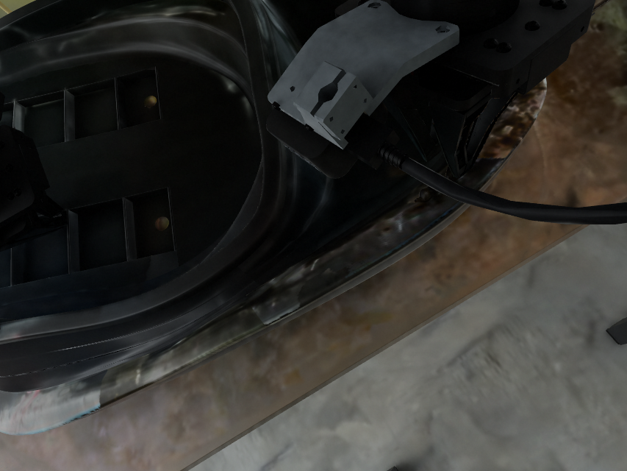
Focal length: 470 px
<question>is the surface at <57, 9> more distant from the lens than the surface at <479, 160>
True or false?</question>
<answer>True.</answer>
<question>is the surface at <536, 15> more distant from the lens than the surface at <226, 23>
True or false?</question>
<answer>False.</answer>
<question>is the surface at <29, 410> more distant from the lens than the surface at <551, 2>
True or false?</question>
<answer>True.</answer>
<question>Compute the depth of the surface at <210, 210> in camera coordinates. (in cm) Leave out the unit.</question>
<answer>40.4</answer>
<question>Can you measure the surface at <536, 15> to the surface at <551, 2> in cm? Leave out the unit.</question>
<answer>1.0</answer>
